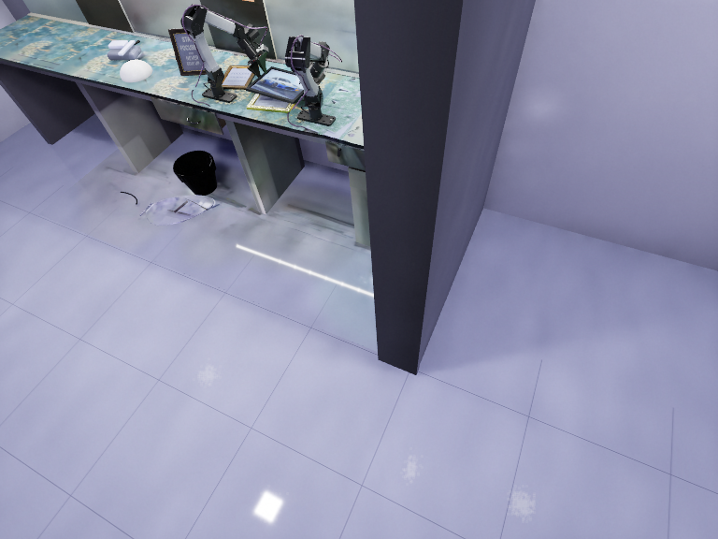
Point (x=249, y=356) has a depth from the camera of 224 cm.
The camera is separated from the drawer at (x=164, y=108) by 241 cm.
Point (x=404, y=26) sits 80 cm from the camera.
